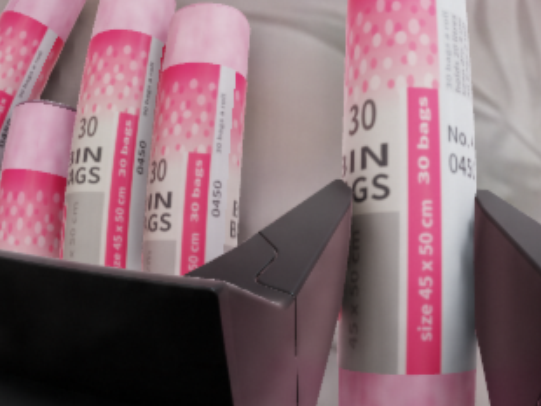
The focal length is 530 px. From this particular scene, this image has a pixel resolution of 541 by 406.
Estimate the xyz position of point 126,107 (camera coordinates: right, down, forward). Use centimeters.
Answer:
(-4.3, -2.8, 15.0)

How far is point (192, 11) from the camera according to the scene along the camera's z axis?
0.15 metres

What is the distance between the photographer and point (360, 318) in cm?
9.2

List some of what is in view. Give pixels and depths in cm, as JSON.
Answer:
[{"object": "pink roll", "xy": [390, 82], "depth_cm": 9.7}]

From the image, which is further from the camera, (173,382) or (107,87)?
(107,87)

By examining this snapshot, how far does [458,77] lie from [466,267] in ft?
0.12

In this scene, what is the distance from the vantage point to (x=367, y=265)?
9.3 cm

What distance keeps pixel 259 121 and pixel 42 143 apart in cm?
7.0

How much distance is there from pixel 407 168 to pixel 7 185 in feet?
0.39

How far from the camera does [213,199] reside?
14.2cm

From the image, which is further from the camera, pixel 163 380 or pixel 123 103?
pixel 123 103

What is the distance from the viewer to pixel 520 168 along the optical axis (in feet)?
0.51

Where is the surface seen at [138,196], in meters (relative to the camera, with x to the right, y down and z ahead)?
(-0.038, -0.002, 0.150)

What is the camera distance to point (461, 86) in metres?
0.10

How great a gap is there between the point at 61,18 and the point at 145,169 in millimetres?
70

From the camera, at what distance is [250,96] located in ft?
0.57

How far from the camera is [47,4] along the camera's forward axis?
0.544ft

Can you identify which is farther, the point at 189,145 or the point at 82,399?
the point at 189,145
